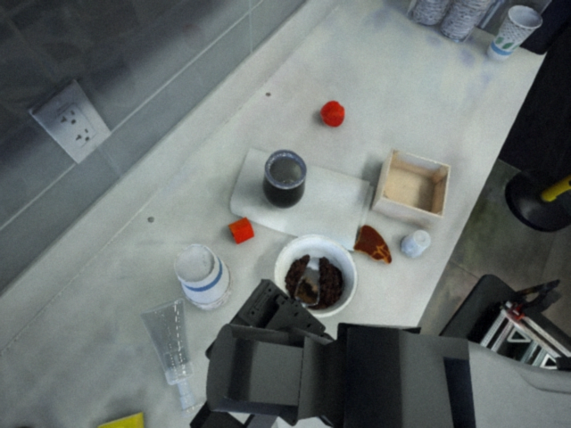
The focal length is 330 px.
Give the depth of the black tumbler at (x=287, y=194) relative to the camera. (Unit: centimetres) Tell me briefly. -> That's 64.2 centimetres.
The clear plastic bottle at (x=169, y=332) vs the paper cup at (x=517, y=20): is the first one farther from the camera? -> no
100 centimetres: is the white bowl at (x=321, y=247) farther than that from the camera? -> no
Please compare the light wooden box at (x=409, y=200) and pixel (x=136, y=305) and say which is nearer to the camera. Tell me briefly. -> Pixel (x=136, y=305), by the look of it.
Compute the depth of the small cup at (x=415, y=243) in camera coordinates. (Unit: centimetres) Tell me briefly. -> It's about 66.2 centimetres away.
